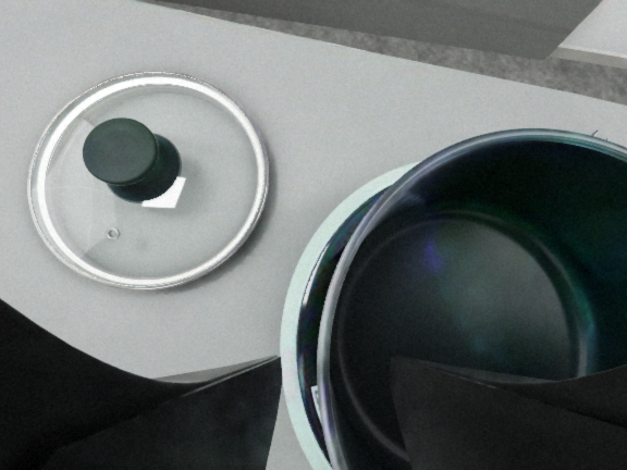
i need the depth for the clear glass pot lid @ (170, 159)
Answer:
244 millimeters
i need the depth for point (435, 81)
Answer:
308 millimeters
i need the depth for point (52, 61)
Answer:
297 millimeters
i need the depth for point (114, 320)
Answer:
260 millimeters
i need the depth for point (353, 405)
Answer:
183 millimeters
